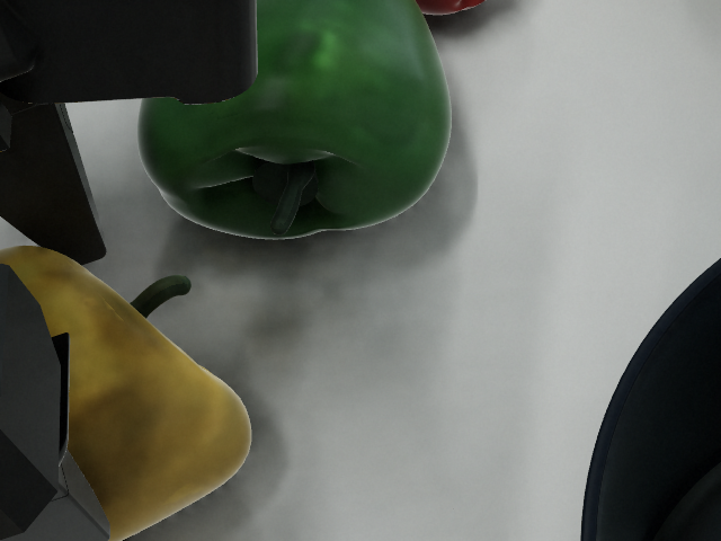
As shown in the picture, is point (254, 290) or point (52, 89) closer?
point (52, 89)

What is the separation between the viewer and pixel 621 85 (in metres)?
0.386

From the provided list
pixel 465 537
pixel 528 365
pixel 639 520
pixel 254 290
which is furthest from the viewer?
pixel 254 290

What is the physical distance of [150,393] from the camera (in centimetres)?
28.5

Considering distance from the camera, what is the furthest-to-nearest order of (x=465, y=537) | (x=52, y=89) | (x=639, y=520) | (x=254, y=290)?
(x=254, y=290) > (x=465, y=537) > (x=639, y=520) > (x=52, y=89)

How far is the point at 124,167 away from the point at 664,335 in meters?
0.207

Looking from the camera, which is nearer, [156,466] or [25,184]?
[156,466]

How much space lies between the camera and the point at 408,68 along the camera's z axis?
1.092 feet

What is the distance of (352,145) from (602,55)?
113 mm

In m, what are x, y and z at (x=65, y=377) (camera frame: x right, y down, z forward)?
(-0.051, 0.018, 0.214)

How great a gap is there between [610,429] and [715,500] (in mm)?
91

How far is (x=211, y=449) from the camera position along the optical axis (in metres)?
0.291

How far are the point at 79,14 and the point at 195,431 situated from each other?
0.114 meters

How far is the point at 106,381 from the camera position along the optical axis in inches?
11.07

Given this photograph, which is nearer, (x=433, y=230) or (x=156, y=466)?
(x=156, y=466)

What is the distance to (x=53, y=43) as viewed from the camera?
210 mm

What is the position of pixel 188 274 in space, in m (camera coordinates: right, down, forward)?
(-0.050, 0.001, 0.364)

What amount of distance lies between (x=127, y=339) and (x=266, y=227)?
0.242 feet

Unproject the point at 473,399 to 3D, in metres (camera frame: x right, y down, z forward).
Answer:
(0.030, 0.034, 0.330)

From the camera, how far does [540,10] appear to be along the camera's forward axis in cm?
40.8

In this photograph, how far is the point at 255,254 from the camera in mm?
365

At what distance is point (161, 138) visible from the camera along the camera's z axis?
32.9 centimetres

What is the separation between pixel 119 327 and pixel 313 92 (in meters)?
0.078
